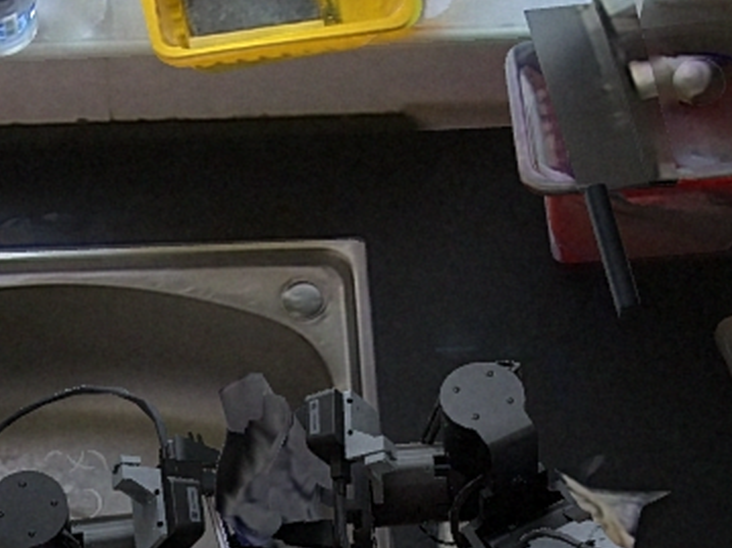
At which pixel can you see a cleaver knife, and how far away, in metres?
(604, 127), 1.924 metres

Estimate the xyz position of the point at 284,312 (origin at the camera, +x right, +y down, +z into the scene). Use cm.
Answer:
(-6.8, 3.2, 205.4)

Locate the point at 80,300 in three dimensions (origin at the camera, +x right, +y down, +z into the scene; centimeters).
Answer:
(-24.1, 2.3, 207.2)

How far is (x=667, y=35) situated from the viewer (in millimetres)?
1970

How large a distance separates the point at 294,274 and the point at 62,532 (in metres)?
0.460

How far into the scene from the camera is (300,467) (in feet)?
5.541

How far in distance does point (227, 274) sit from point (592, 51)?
363mm

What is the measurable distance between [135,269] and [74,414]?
19.9 centimetres

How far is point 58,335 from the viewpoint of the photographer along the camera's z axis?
2.118m

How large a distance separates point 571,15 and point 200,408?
50.4 centimetres

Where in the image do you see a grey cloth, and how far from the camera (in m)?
(276, 485), 1.688 m

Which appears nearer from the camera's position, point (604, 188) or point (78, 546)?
point (78, 546)

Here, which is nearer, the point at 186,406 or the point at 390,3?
the point at 390,3

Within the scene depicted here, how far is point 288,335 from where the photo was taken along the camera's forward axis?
205.1 centimetres

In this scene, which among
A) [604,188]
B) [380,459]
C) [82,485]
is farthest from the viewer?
[82,485]

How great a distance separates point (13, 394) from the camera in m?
2.191

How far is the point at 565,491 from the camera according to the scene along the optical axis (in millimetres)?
1706

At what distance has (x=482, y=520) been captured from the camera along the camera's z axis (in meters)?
1.689

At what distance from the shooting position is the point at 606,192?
1882mm
